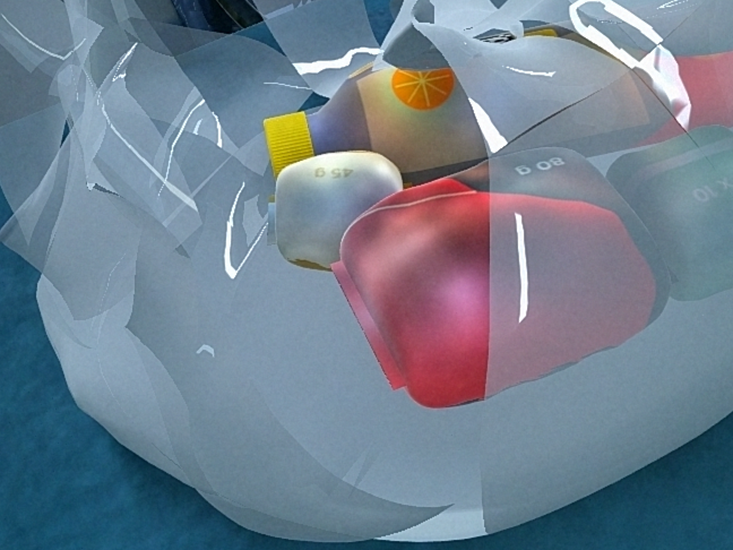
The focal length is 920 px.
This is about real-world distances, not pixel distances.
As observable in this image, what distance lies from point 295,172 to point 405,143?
50 mm

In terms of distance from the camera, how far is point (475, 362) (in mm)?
311

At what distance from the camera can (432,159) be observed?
390 millimetres

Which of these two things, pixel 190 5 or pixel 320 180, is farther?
pixel 190 5

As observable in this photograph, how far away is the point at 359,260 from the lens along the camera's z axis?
0.337m

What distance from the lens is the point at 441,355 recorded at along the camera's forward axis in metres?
0.308

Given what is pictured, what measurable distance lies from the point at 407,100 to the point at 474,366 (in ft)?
0.417

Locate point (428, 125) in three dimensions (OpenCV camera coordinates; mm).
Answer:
(26, -62, 383)

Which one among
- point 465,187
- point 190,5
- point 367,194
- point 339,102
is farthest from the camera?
point 190,5

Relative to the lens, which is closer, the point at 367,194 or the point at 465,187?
the point at 465,187

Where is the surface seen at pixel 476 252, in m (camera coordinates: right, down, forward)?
(0.038, -0.008, 0.313)

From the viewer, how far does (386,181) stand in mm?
364

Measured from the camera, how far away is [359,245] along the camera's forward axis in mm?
338

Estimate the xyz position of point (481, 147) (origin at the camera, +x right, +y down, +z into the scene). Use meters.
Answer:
(0.049, -0.054, 0.391)

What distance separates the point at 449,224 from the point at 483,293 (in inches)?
1.17

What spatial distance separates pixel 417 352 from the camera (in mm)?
309

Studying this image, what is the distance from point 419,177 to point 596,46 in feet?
0.303

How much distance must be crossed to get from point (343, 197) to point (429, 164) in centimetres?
5.0

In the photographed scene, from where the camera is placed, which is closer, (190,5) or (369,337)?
(369,337)

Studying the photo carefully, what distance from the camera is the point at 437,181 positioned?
34.4 centimetres

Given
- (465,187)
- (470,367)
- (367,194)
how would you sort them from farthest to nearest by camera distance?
(367,194)
(465,187)
(470,367)

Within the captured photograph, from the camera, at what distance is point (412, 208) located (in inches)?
13.05
